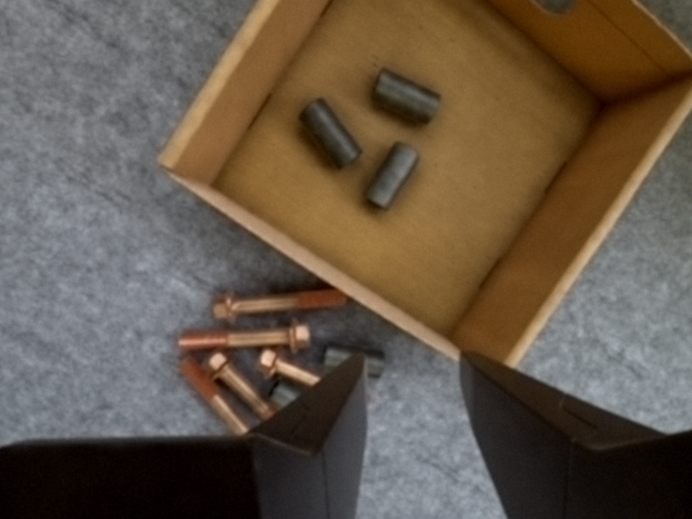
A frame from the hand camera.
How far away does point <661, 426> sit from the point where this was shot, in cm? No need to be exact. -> Depth: 26 centimeters.
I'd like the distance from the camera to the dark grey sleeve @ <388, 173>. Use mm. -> 203 millimeters or so.
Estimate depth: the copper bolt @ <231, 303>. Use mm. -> Roughly 208 millimeters from the viewpoint.
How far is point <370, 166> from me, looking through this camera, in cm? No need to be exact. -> 22 centimeters from the camera.
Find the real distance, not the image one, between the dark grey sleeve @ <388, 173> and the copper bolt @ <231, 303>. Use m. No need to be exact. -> Around 0.11 meters.
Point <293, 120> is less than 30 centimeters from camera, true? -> Yes.
